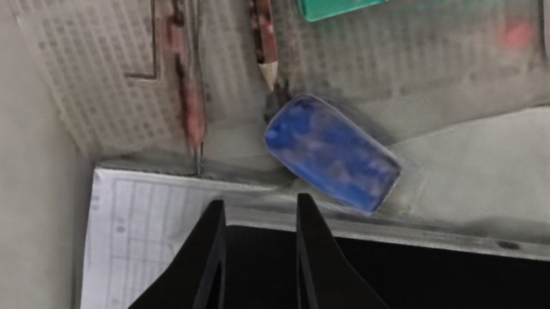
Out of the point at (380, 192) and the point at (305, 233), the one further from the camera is the point at (380, 192).
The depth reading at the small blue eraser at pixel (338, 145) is 18.3 centimeters.
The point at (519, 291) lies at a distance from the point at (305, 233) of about 13.7 centimeters.
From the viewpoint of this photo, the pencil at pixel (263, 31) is 17.4 centimeters away.
